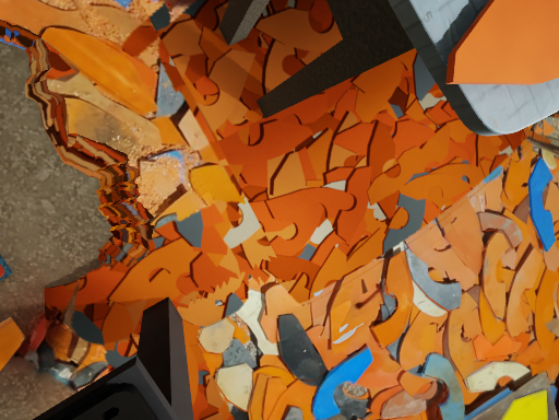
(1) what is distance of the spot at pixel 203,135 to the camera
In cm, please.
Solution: 60.9 cm.
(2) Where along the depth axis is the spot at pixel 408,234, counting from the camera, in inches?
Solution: 27.8 in.
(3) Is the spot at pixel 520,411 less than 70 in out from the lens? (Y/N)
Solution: Y.
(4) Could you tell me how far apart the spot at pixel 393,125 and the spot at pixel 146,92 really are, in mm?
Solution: 398 mm.
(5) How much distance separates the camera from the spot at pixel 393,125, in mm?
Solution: 664 mm.
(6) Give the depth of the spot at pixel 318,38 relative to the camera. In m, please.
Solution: 0.618 m.
